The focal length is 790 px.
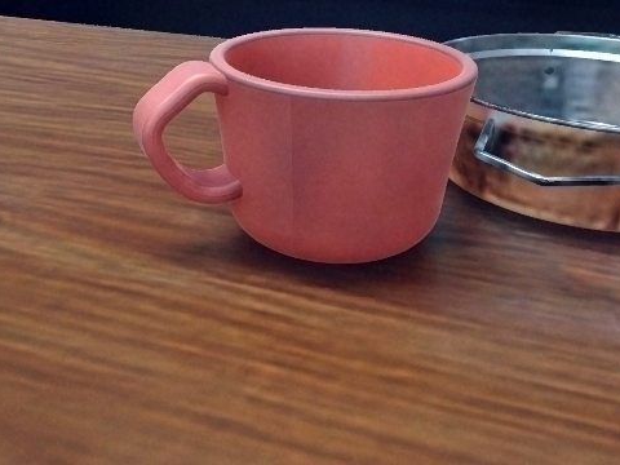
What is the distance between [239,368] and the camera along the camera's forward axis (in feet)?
0.47

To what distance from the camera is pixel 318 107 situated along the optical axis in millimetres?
153

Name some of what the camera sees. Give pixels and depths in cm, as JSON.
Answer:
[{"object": "pink cup", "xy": [340, 165], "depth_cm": 15.9}]

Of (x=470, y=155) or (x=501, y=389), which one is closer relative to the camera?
(x=501, y=389)

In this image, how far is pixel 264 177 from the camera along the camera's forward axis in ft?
0.55

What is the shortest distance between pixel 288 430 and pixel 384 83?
0.10 meters

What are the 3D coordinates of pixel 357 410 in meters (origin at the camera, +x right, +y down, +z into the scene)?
(0.008, 0.030, 0.134)

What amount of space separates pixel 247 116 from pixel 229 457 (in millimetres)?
71

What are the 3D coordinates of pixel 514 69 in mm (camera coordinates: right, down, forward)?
(68, -54, 265)

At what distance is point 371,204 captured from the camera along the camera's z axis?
0.542 ft

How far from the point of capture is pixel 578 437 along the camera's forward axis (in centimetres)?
13.1

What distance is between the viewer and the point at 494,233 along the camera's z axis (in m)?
0.20

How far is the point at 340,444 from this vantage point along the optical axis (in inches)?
4.96

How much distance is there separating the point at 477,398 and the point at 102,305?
0.08 metres

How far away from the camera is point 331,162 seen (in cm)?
15.9

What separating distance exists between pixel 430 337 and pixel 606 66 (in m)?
0.15

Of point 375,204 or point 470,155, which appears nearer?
point 375,204

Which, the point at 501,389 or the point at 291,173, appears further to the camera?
the point at 291,173
